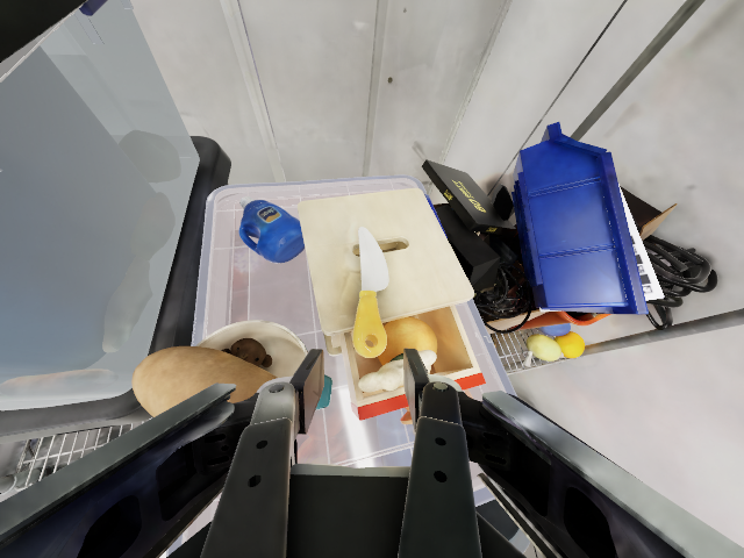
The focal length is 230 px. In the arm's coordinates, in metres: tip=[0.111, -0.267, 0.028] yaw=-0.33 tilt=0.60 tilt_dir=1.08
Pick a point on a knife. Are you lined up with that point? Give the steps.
Knife: pixel (364, 321)
Where the gripper would land, going straight down: (356, 375)
Error right in the image: about 0.003 m
Error up in the image: about 0.036 m
Image right, in the arm's axes = (cos(yaw), sin(yaw)) = (cos(-0.33), sin(-0.33)) = (0.946, -0.324)
Image up, in the arm's axes = (-sin(yaw), cos(yaw)) = (0.324, 0.946)
Move = error right * image right + error up * image up = 0.003 * (0.946, -0.324) + 0.036 * (0.324, 0.946) = (0.015, 0.033) m
New position = tip + move = (0.111, -0.267) + (0.015, 0.033) = (0.126, -0.234) m
Length of the move = sqrt(0.015^2 + 0.033^2) = 0.036 m
Lined up (within 0.02 m)? 0.036 >= 0.02, so no
